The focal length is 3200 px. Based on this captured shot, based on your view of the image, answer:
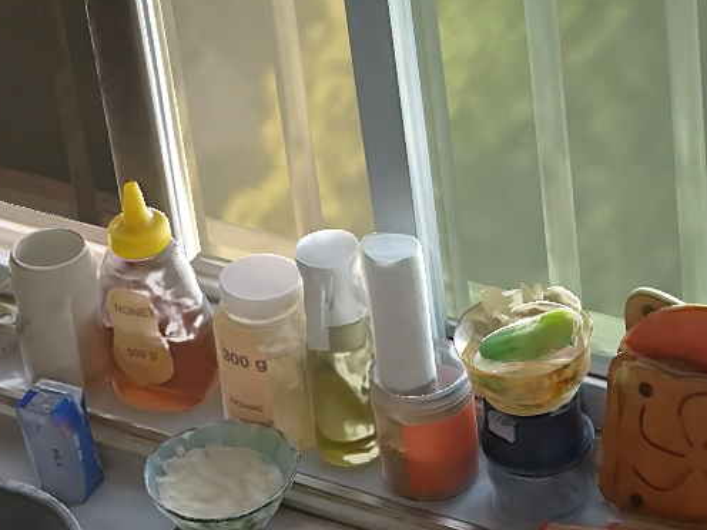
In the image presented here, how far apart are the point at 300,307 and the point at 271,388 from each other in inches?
2.95

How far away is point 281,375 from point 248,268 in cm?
9.4

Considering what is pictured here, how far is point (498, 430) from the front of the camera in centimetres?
258.0

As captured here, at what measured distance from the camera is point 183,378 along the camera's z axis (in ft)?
9.13

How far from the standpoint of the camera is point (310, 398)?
8.896ft

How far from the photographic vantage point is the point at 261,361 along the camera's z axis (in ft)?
8.78

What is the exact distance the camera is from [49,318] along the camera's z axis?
2.79m

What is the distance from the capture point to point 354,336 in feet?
8.70

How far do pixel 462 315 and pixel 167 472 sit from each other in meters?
0.30

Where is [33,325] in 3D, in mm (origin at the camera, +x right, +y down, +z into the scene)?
(-281, 53, 2806)

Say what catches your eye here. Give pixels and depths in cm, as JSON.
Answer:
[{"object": "blue milk carton", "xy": [63, 460], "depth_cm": 274.5}, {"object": "dark cylindrical container", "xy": [533, 479], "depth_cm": 259.1}, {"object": "green flour bowl", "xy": [244, 486], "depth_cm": 267.9}, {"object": "brown rounded square slab", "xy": [607, 448], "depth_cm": 260.5}]

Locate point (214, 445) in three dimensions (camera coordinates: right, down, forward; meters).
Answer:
(-0.118, 0.153, 2.717)

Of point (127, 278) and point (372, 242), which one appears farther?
point (127, 278)

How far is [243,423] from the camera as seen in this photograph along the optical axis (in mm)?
2710

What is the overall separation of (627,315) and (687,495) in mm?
152

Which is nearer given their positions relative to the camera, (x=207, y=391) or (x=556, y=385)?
(x=556, y=385)

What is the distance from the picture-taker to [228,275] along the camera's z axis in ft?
8.79
